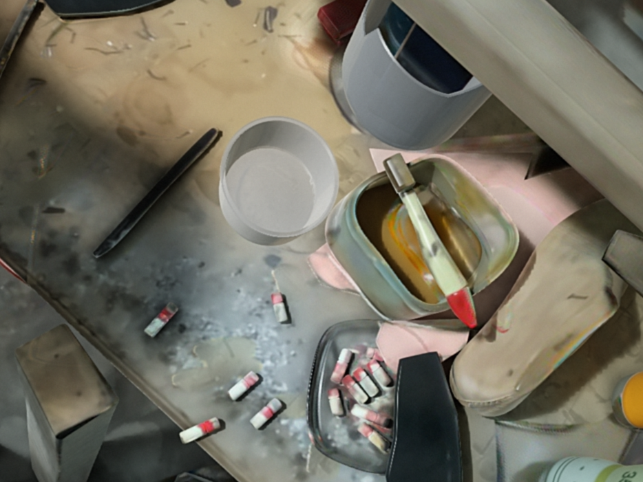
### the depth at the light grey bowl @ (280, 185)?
It's 48.7 centimetres away.

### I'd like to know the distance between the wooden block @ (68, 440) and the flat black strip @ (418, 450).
About 25.4 centimetres.

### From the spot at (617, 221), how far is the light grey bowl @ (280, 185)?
Somewhere around 29.8 centimetres.

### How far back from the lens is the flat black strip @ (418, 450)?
I'd say 44.0 centimetres.

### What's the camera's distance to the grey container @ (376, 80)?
Around 47.0 centimetres.

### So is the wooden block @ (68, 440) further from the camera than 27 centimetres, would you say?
Yes.

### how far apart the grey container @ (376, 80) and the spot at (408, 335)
I get 20.1 centimetres.

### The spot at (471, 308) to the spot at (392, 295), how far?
Close to 5.6 centimetres.

